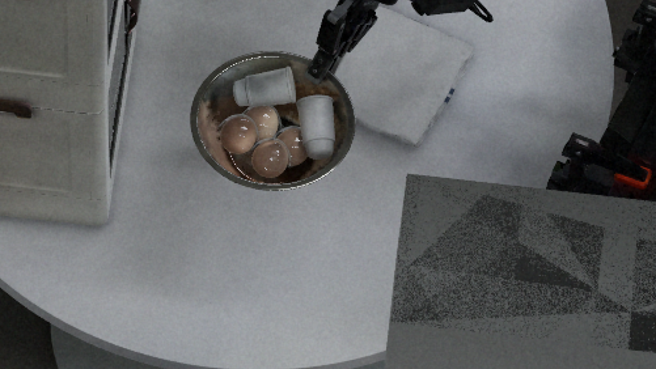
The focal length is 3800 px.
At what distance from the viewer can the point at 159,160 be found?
4.724 metres

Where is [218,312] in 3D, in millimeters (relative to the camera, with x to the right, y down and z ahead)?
(-134, 155, 4622)

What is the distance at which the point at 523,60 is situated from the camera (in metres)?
4.820

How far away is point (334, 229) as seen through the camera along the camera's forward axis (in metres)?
4.687

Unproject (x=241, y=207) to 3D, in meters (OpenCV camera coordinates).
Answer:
(-0.107, 0.028, 4.696)

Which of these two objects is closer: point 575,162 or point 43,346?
point 575,162

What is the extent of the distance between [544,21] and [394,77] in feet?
0.725

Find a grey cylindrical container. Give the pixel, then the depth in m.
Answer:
(316,114), 4.455 m

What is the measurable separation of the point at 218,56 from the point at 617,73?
41.69 inches

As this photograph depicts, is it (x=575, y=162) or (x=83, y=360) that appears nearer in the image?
(x=575, y=162)

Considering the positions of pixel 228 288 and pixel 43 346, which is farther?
pixel 43 346

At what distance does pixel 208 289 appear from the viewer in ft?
15.213

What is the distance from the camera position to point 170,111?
4759mm

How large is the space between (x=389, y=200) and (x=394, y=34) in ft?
0.758

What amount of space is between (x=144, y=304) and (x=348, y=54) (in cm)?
42.4

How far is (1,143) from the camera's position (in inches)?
178.17

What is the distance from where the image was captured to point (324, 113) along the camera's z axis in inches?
175.51

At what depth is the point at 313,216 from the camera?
469.4 cm

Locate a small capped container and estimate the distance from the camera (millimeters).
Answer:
(271, 84), 4473 millimeters
